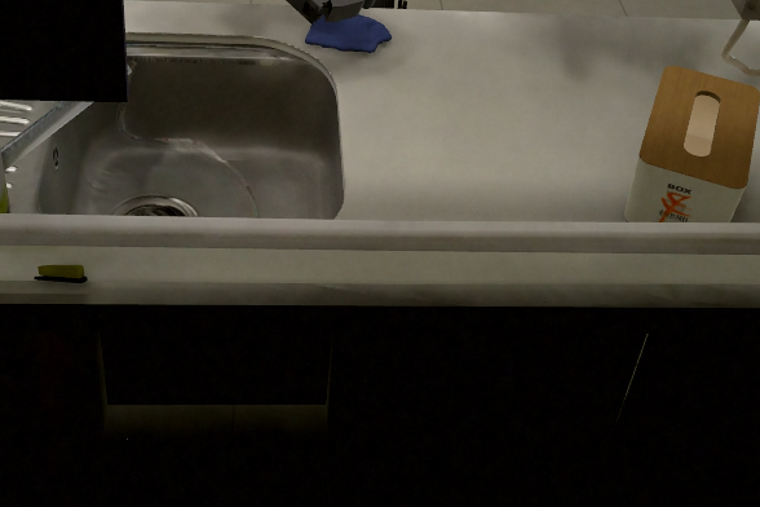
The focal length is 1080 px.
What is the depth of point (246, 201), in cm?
152.0
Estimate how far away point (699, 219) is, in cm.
125.7
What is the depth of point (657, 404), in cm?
131.4
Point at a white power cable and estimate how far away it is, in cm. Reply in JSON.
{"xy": [742, 67], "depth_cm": 112.4}
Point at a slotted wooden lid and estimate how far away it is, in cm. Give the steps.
Position in the image: (677, 110)
Endpoints: (651, 111), (753, 140)
Size in the image = sqrt((753 - 651)^2 + (140 - 111)^2) = 106 px
Physical size: about 12.3 cm
Depth = focal length * physical size / size in the image = 1080 * 12.3 / 106 = 125.3 cm
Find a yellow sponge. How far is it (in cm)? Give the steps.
Position in the image: (52, 273)
Endpoints: (40, 274), (84, 274)
Size in the image = 84 - 40 = 44 px
Physical size: about 4.6 cm
Depth = focal length * physical size / size in the image = 1080 * 4.6 / 44 = 112.9 cm
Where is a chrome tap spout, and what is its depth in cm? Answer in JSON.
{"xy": [48, 123], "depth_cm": 117.2}
